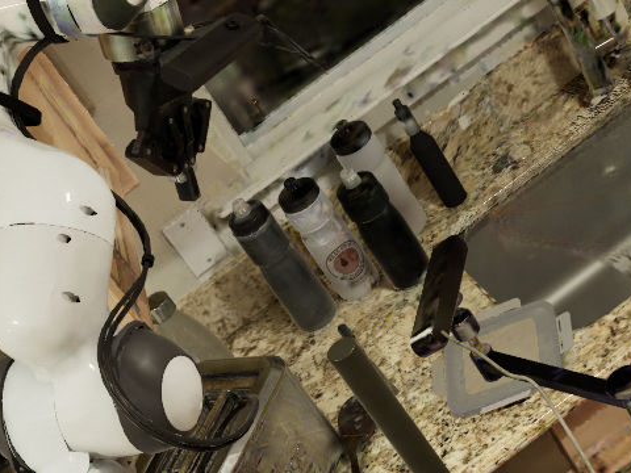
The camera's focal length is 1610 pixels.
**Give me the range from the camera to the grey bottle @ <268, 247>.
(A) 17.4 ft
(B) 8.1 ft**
B

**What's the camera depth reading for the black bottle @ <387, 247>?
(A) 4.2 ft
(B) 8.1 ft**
B

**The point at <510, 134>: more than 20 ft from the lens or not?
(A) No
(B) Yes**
A

